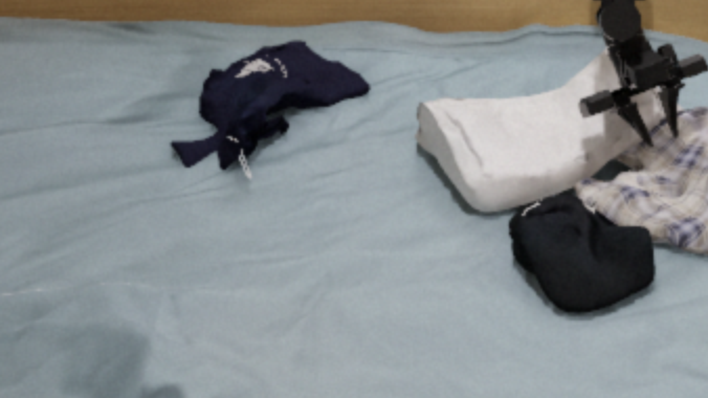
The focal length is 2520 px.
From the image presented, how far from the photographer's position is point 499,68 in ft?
12.951

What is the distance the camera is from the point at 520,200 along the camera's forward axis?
3.626m

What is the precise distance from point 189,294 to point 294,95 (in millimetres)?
429

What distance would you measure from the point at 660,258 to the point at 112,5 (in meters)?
1.075

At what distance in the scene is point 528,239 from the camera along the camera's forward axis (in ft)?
11.376

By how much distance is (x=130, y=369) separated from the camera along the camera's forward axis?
3357mm

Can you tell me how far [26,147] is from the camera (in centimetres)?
379.9

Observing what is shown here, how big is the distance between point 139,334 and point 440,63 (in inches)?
31.96

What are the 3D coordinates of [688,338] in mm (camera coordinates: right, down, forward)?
(448, 187, 3361)

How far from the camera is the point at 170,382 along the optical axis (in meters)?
3.332

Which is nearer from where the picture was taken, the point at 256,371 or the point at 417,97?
the point at 256,371

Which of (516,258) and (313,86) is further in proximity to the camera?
(313,86)

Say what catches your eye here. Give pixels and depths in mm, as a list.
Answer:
- dark navy cloth (325, 84): 3858 mm
- black cap (585, 275): 3418 mm

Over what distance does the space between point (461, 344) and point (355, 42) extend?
779 mm

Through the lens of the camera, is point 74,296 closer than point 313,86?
Yes

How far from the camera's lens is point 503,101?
12.502ft

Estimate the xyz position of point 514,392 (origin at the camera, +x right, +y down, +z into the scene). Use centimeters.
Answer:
(20.9, 25.3, 327.2)

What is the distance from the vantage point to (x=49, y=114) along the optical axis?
12.780ft
